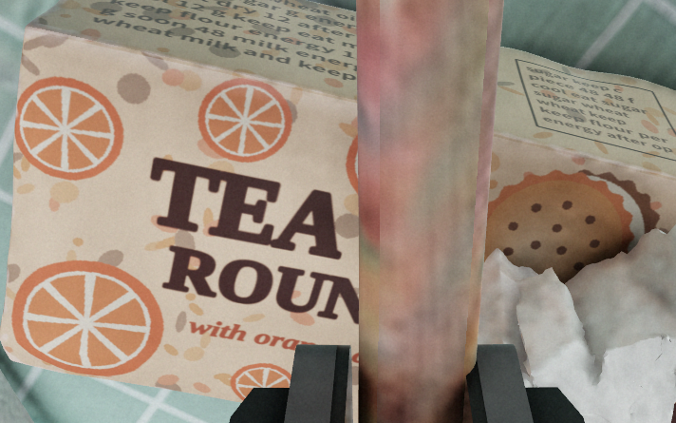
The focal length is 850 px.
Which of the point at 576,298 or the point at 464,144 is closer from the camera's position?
the point at 464,144

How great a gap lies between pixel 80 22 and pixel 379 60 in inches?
4.22

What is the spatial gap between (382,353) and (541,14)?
0.138 metres

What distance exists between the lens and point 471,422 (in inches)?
3.70

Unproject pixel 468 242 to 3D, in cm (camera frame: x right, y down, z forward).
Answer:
(1.4, 0.3, 8.9)

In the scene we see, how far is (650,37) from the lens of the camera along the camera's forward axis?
0.210 m

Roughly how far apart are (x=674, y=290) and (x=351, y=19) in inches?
3.79

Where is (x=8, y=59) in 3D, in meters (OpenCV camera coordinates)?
(-0.084, -0.039, 0.221)

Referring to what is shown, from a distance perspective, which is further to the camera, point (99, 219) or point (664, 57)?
point (664, 57)

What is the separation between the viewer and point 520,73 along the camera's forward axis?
200 mm

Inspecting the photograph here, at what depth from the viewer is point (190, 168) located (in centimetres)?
17.6

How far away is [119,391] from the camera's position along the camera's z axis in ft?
0.919

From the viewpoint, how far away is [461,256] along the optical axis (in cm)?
8.9

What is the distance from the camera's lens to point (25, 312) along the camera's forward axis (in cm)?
19.7

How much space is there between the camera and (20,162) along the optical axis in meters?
0.177

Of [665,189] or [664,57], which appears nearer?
[665,189]

